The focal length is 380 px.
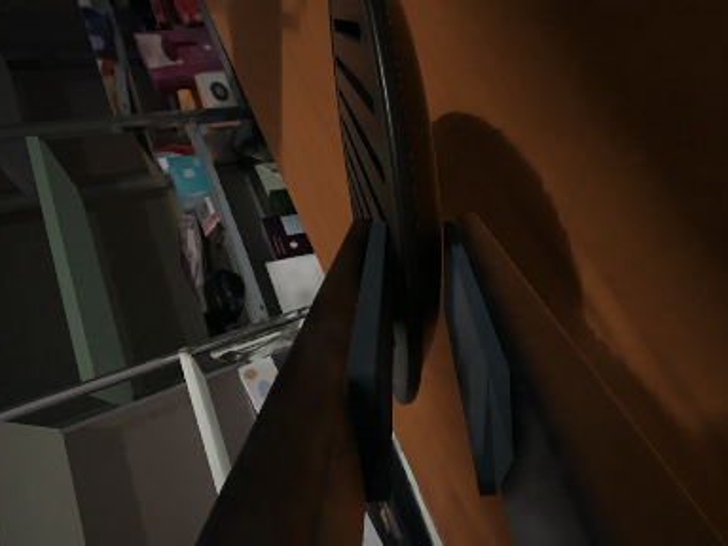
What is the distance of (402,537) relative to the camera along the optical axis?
1069mm

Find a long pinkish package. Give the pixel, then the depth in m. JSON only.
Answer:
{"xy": [196, 253], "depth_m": 1.444}

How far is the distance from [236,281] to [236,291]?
0.037 metres

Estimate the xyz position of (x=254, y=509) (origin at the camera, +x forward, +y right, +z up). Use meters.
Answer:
(0.025, -0.007, -0.015)

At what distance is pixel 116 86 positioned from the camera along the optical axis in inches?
62.47

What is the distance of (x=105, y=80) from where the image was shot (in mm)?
1602

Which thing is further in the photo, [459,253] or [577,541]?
[459,253]

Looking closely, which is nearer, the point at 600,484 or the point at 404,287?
the point at 600,484

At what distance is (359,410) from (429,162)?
0.135 ft

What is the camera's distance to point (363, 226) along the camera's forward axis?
0.070 metres

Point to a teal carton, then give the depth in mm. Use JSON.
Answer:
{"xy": [190, 198], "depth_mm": 1538}

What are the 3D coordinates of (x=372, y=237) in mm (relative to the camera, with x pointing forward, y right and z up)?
(67, 2, 6)

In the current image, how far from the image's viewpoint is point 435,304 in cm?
7.2

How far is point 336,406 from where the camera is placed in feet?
0.109

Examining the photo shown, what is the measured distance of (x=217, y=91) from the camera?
1728 mm

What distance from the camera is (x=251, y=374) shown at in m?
1.169

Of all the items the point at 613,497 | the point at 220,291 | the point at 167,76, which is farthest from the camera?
the point at 167,76

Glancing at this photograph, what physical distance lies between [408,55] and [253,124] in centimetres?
186.6

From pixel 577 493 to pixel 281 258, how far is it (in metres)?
1.510
